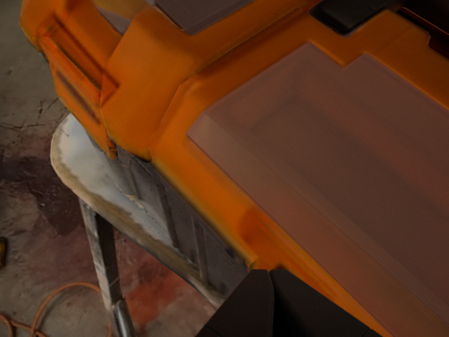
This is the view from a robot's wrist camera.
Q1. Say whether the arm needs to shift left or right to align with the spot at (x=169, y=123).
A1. left

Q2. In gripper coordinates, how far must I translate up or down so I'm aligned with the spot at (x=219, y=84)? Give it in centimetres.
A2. 4.3 up

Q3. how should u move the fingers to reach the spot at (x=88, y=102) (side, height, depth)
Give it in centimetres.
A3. 7.7 to the left, 3.2 up and 12.3 forward

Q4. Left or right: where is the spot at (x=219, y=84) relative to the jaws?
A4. left

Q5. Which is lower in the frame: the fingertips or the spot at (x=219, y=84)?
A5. the fingertips

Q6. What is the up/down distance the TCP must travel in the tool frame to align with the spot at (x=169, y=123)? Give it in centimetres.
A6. 2.6 up

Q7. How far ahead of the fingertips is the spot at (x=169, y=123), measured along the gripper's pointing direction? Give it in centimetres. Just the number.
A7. 9.0

